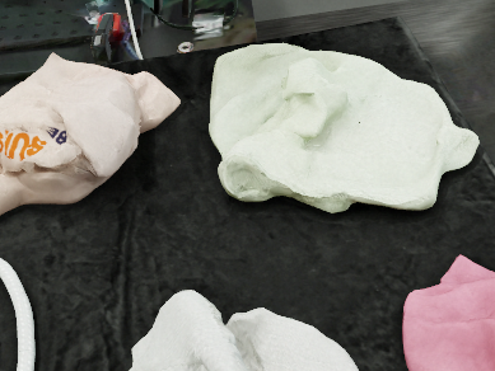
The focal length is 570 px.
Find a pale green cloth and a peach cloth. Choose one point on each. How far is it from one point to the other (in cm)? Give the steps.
Pale green cloth: at (370, 146), depth ≈ 53.3 cm
Peach cloth: at (26, 144), depth ≈ 51.0 cm
Offset in the image plane ≈ 31.6 cm
Depth offset = 53.3 - 51.0 = 2.3 cm
Straight-line distance = √(offset in the image plane² + depth offset²) = √(31.6² + 2.3²) = 31.7 cm
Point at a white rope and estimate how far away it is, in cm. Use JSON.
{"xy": [26, 343], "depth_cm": 45.2}
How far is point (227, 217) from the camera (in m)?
0.524
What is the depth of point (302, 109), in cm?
52.9
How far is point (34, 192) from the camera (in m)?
0.541
